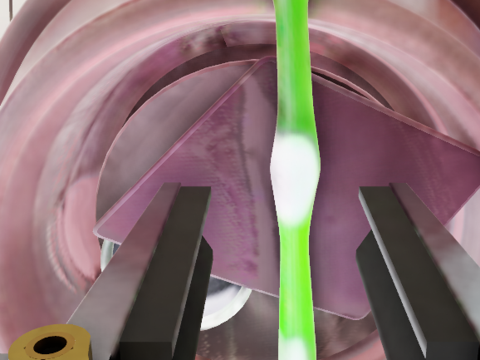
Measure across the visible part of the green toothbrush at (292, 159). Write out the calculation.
True size: about 1.3 cm
Edges: (270, 160), (320, 159)
Apparent size = sqrt((320 - 270)^2 + (160 - 159)^2) = 50 px
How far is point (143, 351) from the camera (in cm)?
8.8
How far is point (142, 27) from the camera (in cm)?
14.5
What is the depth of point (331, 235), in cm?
18.1
